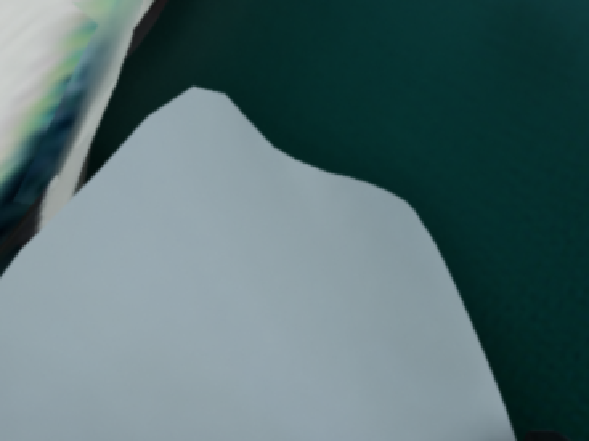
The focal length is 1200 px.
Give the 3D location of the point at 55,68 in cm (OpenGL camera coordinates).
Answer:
(-2.2, 1.4, -11.1)

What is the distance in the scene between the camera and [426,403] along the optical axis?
0.103 metres

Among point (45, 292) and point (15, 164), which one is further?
point (15, 164)

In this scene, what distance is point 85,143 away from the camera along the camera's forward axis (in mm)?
124

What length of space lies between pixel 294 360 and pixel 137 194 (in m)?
0.018

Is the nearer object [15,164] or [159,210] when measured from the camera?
[159,210]

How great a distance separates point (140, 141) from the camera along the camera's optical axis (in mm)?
92

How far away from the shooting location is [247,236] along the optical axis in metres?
0.095

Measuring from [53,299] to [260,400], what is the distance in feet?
0.059

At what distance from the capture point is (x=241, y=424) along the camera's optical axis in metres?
0.093

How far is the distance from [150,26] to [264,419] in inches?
2.18

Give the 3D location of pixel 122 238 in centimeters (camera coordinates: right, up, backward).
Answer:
(-1.3, -0.1, -9.0)

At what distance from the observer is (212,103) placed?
0.096m

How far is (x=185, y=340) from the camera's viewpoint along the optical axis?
91 millimetres

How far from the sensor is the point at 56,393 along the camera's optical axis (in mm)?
89

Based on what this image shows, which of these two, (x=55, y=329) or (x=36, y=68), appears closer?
(x=55, y=329)

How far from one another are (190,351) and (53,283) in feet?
0.038

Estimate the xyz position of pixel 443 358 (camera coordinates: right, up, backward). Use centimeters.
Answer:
(1.3, -1.2, -10.7)

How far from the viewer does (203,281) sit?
0.092 meters

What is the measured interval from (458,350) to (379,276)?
0.012 m

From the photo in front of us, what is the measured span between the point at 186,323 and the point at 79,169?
39mm
